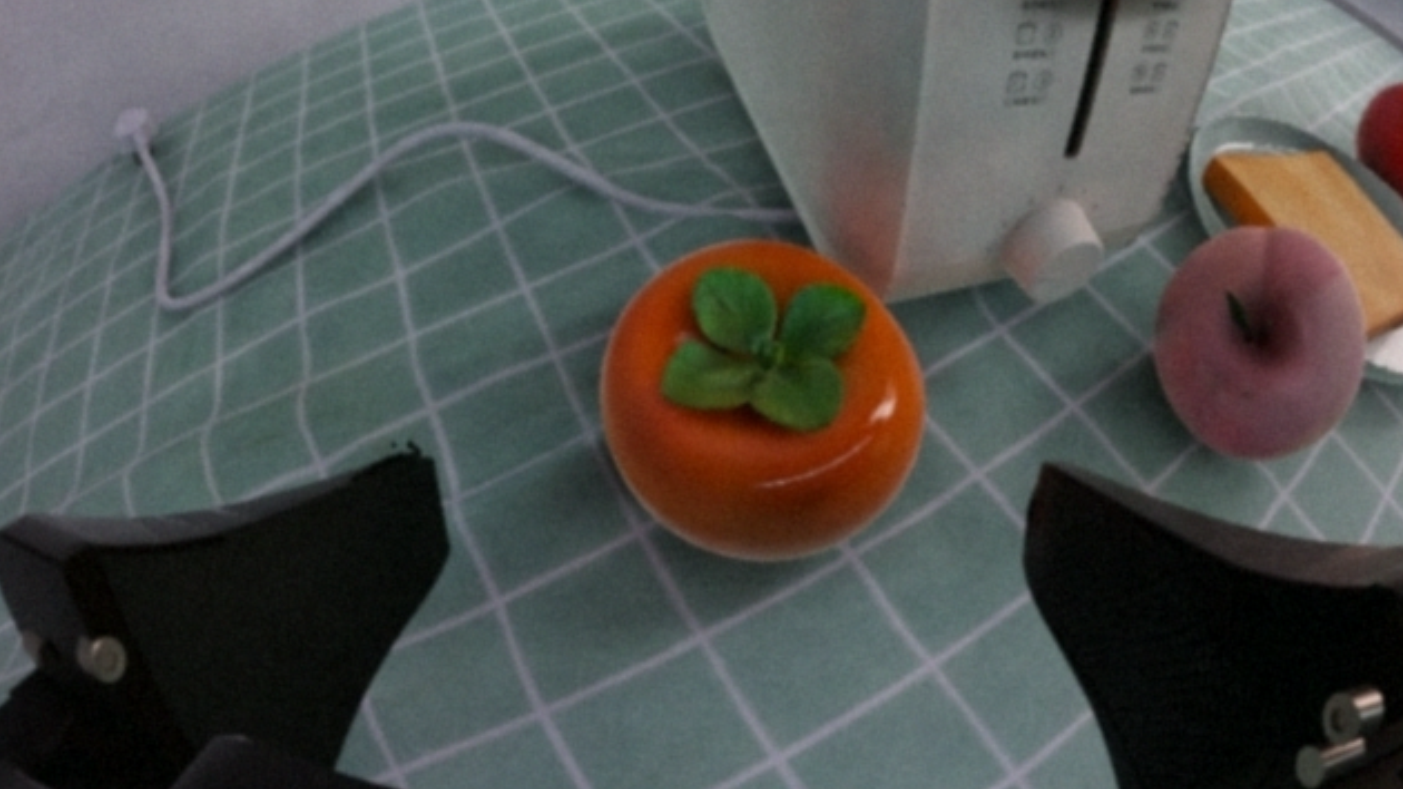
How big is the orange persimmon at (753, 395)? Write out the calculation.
Physical span ≈ 8.0 cm
Opposite edges: (643, 285), (877, 519)
Apparent span = √((877 - 643)² + (519 - 285)²) = 331 px
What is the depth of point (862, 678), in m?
0.16
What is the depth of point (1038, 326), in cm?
23.5
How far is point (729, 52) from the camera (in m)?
0.27
